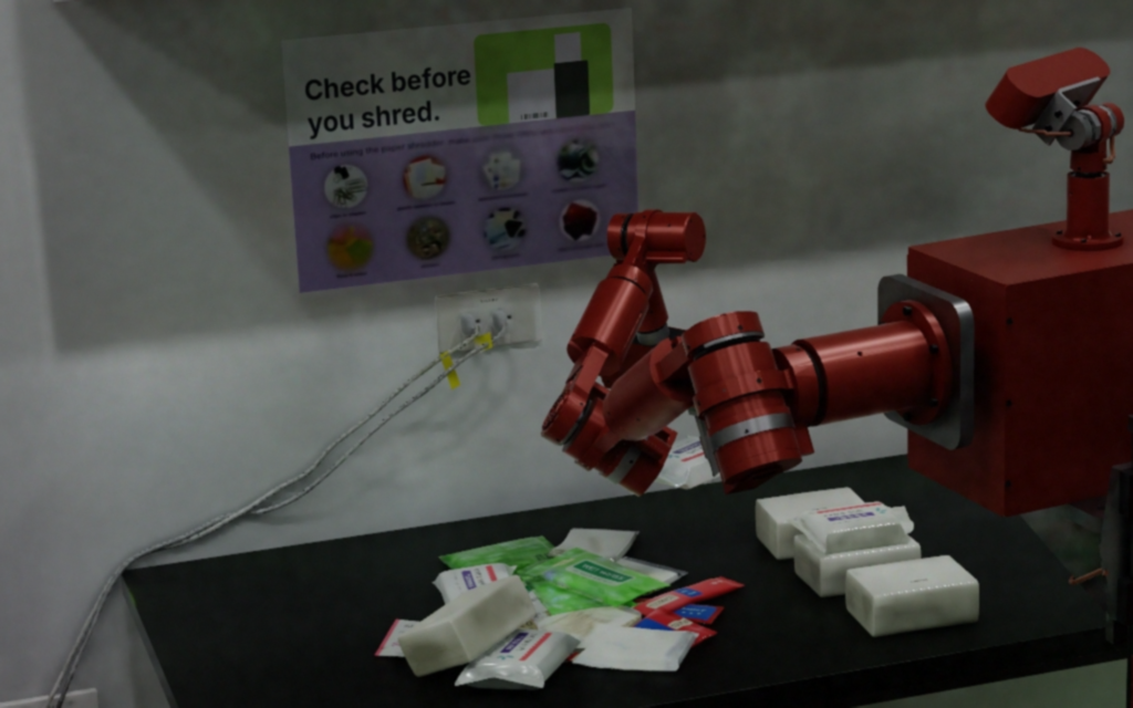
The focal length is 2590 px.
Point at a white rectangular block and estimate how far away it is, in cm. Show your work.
Pixel: (927, 597)
Edges: (846, 605), (979, 585)
Apparent size = √((979 − 846)² + (605 − 585)²) = 134 px
Real size ≈ 14.7 cm
Depth = focal length × real size / apparent size = 2590 × 14.7 / 134 = 284.1 cm
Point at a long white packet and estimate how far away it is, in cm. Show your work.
Pixel: (658, 654)
Edges: (587, 646), (687, 652)
Apparent size = √((687 − 587)² + (652 − 646)²) = 100 px
Real size ≈ 10.7 cm
Depth = focal length × real size / apparent size = 2590 × 10.7 / 100 = 277.1 cm
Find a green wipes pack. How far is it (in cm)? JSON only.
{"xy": [562, 597], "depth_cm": 286.3}
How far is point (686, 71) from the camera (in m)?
3.10
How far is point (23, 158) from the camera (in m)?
2.88
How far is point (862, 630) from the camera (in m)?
2.79
